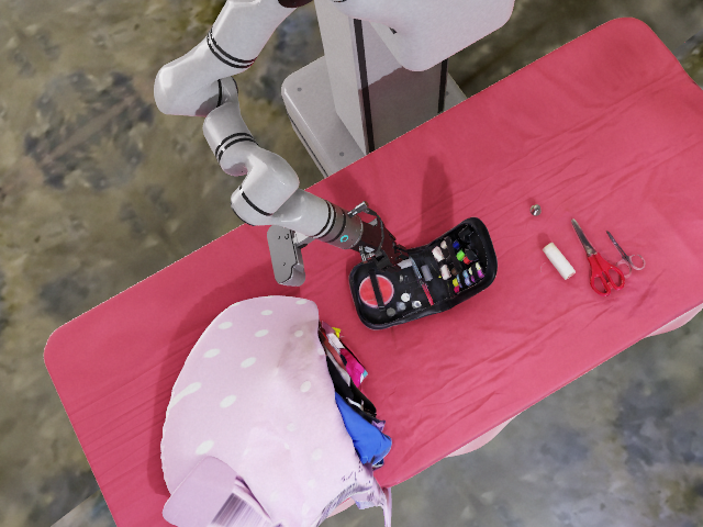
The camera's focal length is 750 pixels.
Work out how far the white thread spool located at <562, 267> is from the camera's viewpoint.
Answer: 1.24 meters.
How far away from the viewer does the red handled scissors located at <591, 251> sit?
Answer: 1.26 meters.
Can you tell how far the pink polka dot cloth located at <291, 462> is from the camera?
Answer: 1.10 meters.
